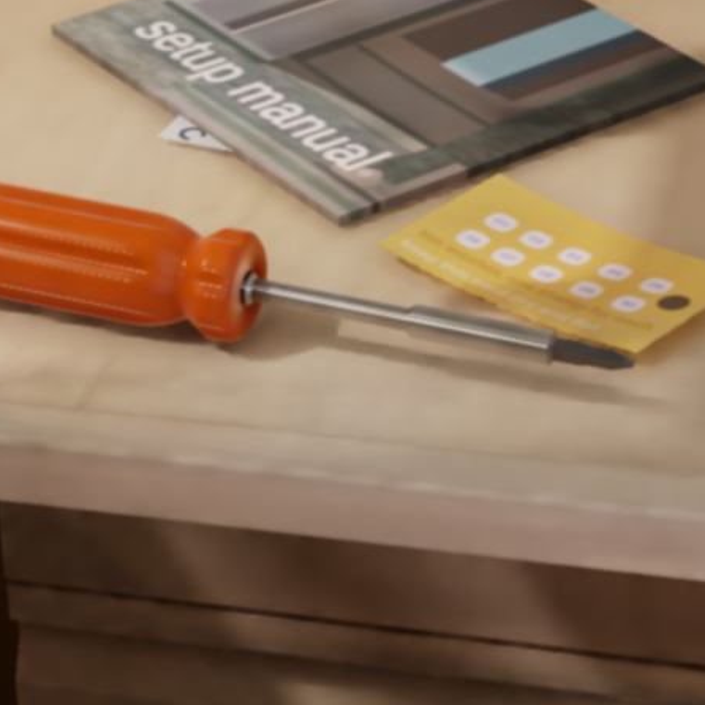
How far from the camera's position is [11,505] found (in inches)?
51.89

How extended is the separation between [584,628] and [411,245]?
393 millimetres

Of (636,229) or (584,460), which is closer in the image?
(584,460)

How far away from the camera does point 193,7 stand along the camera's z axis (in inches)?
41.47

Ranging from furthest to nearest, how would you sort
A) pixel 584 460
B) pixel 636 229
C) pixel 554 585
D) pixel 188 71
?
pixel 554 585 > pixel 188 71 > pixel 636 229 > pixel 584 460

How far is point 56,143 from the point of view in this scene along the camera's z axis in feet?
3.238

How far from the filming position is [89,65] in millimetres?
1030

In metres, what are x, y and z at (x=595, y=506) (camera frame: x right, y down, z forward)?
(0.059, 0.037, 0.817)

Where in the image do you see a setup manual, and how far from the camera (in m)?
(264, 60), 1.020 m

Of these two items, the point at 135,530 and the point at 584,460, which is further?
the point at 135,530

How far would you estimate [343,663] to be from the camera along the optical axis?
1.338 meters

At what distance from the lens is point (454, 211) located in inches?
36.90

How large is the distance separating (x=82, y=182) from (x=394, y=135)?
0.299ft

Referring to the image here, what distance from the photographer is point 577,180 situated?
3.151 ft

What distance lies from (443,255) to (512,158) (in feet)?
0.199

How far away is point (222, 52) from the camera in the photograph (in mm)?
1025

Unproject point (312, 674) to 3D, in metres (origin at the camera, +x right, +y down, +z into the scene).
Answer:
(-0.016, 0.127, 1.341)

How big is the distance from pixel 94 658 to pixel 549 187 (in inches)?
18.30
